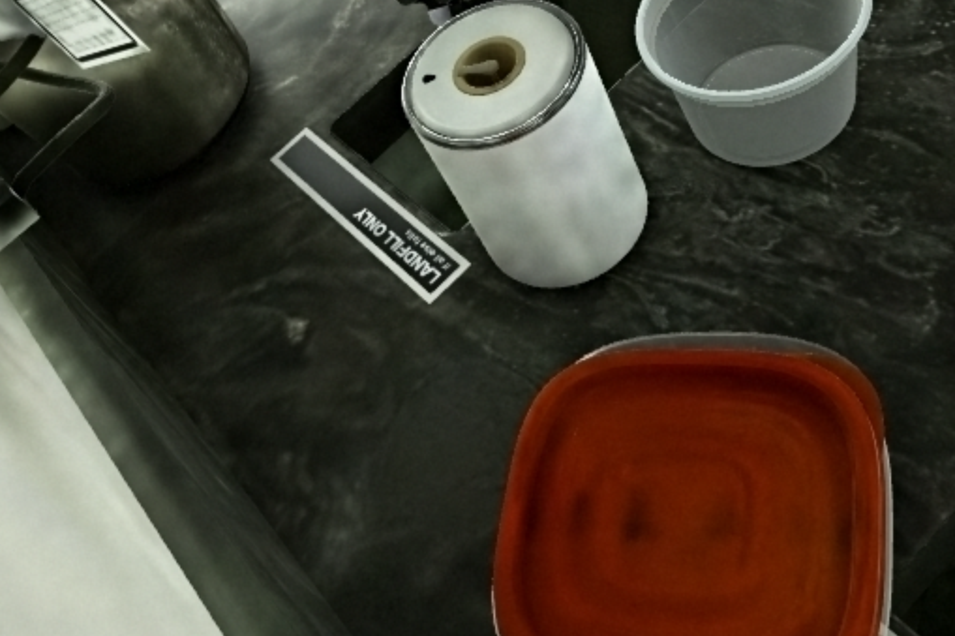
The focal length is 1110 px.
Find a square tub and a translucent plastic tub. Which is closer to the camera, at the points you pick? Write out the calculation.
Square tub: pixel (676, 342), depth ≈ 50.4 cm
Translucent plastic tub: pixel (727, 59), depth ≈ 64.8 cm
Compare the depths: 50.4 < 64.8
Closer to the camera: square tub
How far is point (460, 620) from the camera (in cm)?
51.4
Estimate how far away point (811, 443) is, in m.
0.450
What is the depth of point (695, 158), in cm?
61.7
